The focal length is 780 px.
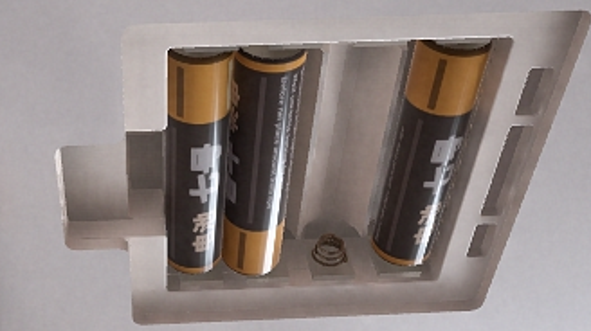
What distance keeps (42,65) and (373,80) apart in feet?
0.17

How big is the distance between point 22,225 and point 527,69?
2.98 inches

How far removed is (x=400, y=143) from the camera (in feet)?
0.41

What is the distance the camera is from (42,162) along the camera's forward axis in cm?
10.6

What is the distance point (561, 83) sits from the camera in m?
0.12

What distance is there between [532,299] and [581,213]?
0.067ft

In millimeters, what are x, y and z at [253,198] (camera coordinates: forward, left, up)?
(122, 7, -5)

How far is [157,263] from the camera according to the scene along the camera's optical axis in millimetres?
127

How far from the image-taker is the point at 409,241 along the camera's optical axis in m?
0.14

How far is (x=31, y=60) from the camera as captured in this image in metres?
0.10

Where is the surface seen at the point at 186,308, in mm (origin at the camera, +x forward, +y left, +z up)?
(135, 19, -25)

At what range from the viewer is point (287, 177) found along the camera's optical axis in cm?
12.2

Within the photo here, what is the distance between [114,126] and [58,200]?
1.6 cm

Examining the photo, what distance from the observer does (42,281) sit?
12.1cm
